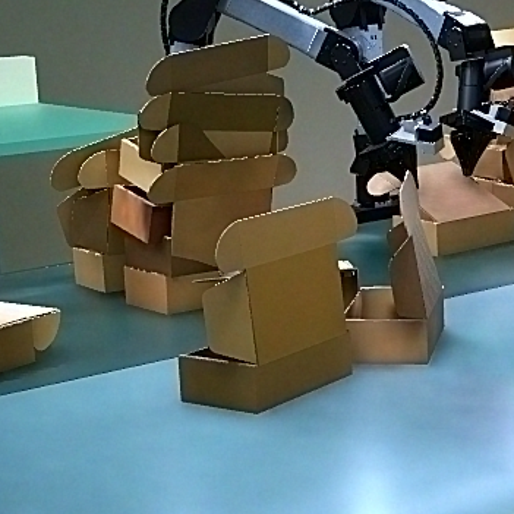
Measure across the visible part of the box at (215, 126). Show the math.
Actual size ≈ 7.5 cm
Opposite edges: (215, 146), (217, 93)
Size in the image = √((217 - 215)² + (146 - 93)²) = 53 px
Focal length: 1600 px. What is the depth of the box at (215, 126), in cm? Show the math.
Depth = focal length · actual size / size in the image = 1600 · 7.5 / 53 = 226.4 cm
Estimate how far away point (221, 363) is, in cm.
180.0
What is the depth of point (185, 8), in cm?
256.9
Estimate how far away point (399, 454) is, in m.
1.643
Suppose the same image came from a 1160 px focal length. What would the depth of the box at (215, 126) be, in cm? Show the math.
Depth = focal length · actual size / size in the image = 1160 · 7.5 / 53 = 164.2 cm
